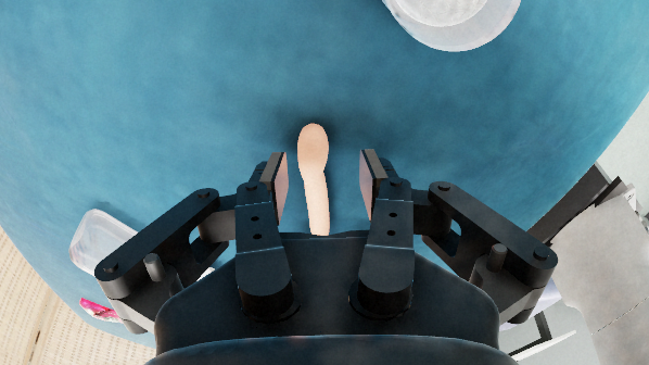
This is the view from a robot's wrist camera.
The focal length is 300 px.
[request] Which side of the fingers is the peach stick seen at <308, 161> on, and how far over?
[reply] 0.8 centimetres to the left.
[request] how far is point <471, 143> away from the gripper tips
[reply] Around 10.9 centimetres.
[request] To aim at point <148, 59>, must I shift up or down in what my camera sees?
[reply] Up.
